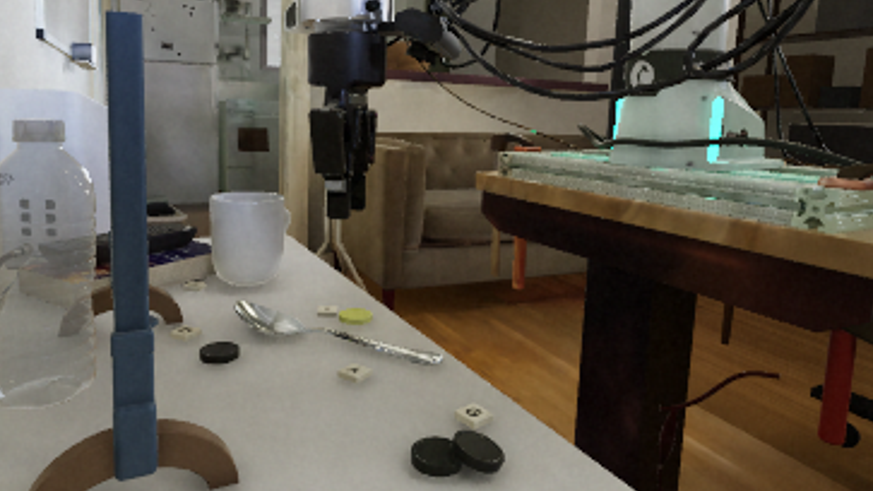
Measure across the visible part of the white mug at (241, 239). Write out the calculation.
Actual size ≈ 7.8 cm
Edges: (211, 239), (283, 239)
Apparent size = 283 − 211 = 72 px
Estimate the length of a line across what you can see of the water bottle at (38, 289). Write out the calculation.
Actual size ≈ 17.4 cm
Edges: (38, 142), (38, 409)
Apparent size = 409 − 142 = 267 px
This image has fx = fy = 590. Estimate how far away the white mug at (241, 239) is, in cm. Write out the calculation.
Depth = focal length × actual size ÷ apparent size = 590 × 7.8 ÷ 72 = 63.9 cm
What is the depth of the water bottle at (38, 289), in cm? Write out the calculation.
Depth = focal length × actual size ÷ apparent size = 590 × 17.4 ÷ 267 = 38.4 cm
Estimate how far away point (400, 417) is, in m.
0.397
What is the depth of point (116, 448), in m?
0.288
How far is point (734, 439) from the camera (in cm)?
155.3
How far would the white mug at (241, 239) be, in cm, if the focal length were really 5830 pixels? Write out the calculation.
Depth = focal length × actual size ÷ apparent size = 5830 × 7.8 ÷ 72 = 631.6 cm
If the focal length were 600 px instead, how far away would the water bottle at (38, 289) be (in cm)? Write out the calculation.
Depth = focal length × actual size ÷ apparent size = 600 × 17.4 ÷ 267 = 39.1 cm
